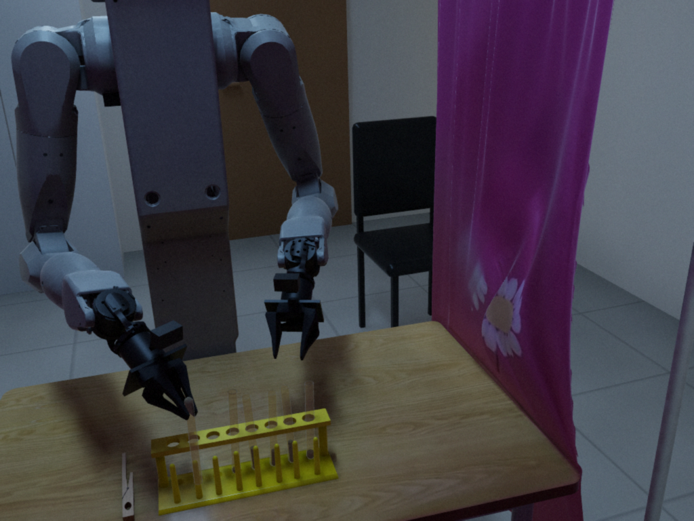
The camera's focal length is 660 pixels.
* **the magenta curtain @ (491, 222) depth:** 1.29 m
* **farther object (the wooden test tube holder @ (127, 493) | the surface at (219, 293)):** the surface at (219, 293)
* **distance camera to the clear test tube @ (194, 438):** 1.02 m
* **camera-to-surface at (646, 475) distance:** 2.18 m
* **nearer item, the yellow test tube rack @ (222, 488) vs the surface at (39, 115):** the yellow test tube rack @ (222, 488)
* **depth to the surface at (355, 486):** 1.09 m
